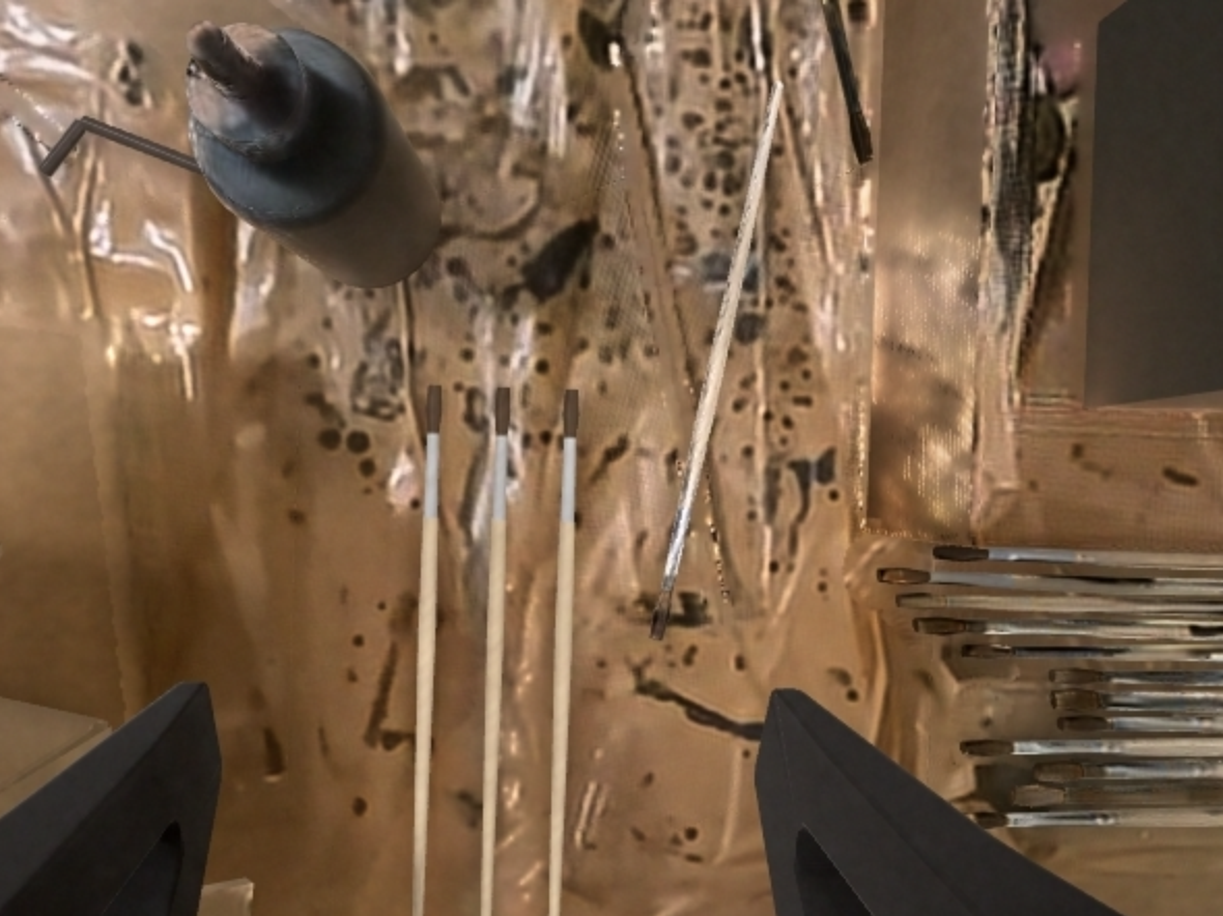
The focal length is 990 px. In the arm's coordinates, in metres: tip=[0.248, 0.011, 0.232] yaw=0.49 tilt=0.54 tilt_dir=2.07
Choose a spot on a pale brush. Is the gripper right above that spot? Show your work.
Pale brush: pixel (496, 529)
Spot straight below the gripper: (490, 573)
Gap right in the picture ≈ 0.002 m
Gap up in the picture ≈ 0.015 m
Picture right, in the arm's axes = (cos(yaw), sin(yaw)) = (cos(0.49), sin(0.49)) = (0.882, 0.471)
Picture up, in the arm's axes = (-sin(yaw), cos(yaw)) = (-0.471, 0.882)
Move = gap right * picture right + gap up * picture up = 0.002 * (0.882, 0.471) + 0.015 * (-0.471, 0.882) = (-0.005, 0.014) m
Goal = tip + move = (0.248, 0.011) + (-0.005, 0.014) = (0.243, 0.025) m
Distance to move = sqrt((-0.005)^2 + 0.014^2) = 0.015 m
Lined up (within 0.02 m)? 0.015 < 0.02, so yes
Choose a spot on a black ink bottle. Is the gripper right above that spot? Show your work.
Black ink bottle: pixel (345, 148)
Spot straight below the gripper: (490, 573)
Gap right in the picture ≈ -0.033 m
Gap up in the picture ≈ 0.102 m
Picture right, in the arm's axes = (cos(yaw), sin(yaw)) = (cos(0.49), sin(0.49)) = (0.882, 0.471)
Picture up, in the arm's axes = (-sin(yaw), cos(yaw)) = (-0.471, 0.882)
Move = gap right * picture right + gap up * picture up = -0.033 * (0.882, 0.471) + 0.102 * (-0.471, 0.882) = (-0.077, 0.074) m
Goal = tip + move = (0.248, 0.011) + (-0.077, 0.074) = (0.171, 0.085) m
Distance to move = sqrt((-0.077)^2 + 0.074^2) = 0.107 m
Lined up (within 0.02 m)? 0.107 >= 0.02, so no
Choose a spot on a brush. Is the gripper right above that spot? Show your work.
Brush: pixel (566, 637)
Spot straight below the gripper: (490, 573)
Gap right in the picture ≈ 0.025 m
Gap up in the picture ≈ -0.020 m
Picture right, in the arm's axes = (cos(yaw), sin(yaw)) = (cos(0.49), sin(0.49)) = (0.882, 0.471)
Picture up, in the arm's axes = (-sin(yaw), cos(yaw)) = (-0.471, 0.882)
Move = gap right * picture right + gap up * picture up = 0.025 * (0.882, 0.471) + (-0.020) * (-0.471, 0.882) = (0.031, -0.006) m
Goal = tip + move = (0.248, 0.011) + (0.031, -0.006) = (0.279, 0.005) m
Distance to move = sqrt(0.031^2 + (-0.006)^2) = 0.032 m
Lined up (within 0.02 m)? 0.032 >= 0.02, so no
